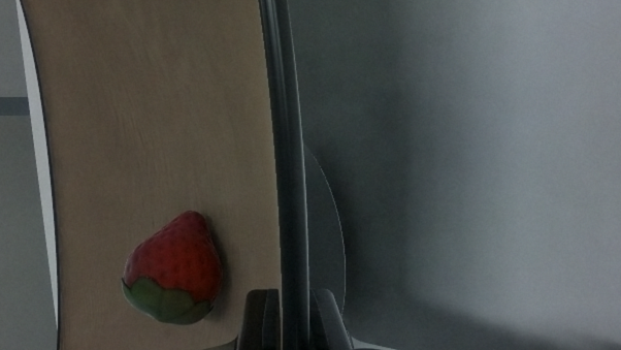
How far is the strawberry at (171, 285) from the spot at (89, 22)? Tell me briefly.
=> That's roughly 108mm.
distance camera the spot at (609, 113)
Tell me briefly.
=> About 115mm from the camera.
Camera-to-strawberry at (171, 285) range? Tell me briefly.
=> 183mm from the camera.
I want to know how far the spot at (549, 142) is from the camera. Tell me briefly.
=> About 125mm.
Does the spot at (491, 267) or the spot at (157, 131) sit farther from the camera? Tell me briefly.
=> That's the spot at (157, 131).
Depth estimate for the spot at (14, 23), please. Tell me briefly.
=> Its depth is about 1018mm.
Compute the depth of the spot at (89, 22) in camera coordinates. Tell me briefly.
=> Close to 225mm.
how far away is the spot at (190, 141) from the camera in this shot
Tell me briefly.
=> Roughly 209mm.
